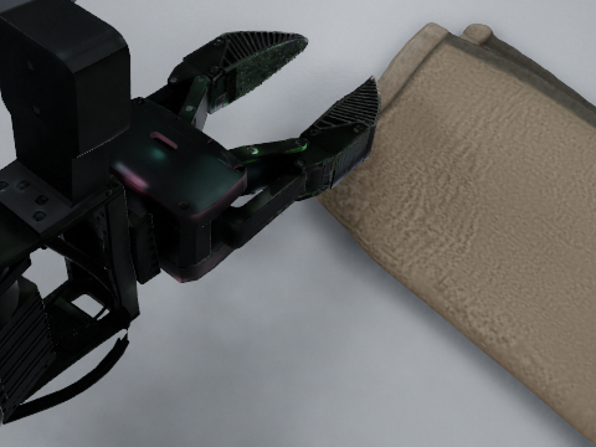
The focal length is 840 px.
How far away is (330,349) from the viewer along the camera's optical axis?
0.482 metres

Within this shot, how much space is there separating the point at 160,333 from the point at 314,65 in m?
0.207

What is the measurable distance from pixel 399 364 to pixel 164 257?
14.6 centimetres

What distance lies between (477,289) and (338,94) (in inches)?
6.63

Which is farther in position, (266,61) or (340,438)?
(266,61)

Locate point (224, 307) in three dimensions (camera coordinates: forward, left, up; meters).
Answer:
(0.504, 0.044, -0.050)

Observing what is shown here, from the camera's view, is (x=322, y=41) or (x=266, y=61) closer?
(x=266, y=61)

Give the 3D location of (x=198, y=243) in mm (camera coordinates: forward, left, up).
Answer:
(413, 49, -10)

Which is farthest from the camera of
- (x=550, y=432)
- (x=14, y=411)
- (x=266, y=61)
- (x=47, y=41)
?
(x=266, y=61)

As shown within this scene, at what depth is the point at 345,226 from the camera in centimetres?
49.9

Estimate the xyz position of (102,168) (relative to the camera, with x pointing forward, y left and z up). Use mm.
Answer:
(353, 81, 23)

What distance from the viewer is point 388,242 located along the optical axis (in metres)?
0.488

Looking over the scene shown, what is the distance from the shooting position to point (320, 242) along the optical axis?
1.681ft

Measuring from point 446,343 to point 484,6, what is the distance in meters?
0.240

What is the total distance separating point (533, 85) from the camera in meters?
0.526

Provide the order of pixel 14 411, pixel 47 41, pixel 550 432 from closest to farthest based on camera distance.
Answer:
1. pixel 47 41
2. pixel 14 411
3. pixel 550 432

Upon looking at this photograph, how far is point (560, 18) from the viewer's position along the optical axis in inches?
21.92

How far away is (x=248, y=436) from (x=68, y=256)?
5.97 inches

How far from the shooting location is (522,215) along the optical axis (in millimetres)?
490

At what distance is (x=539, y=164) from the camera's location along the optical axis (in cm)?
50.3

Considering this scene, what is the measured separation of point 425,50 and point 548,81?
0.263 feet

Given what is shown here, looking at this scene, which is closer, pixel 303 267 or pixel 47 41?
pixel 47 41

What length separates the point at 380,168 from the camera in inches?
19.91
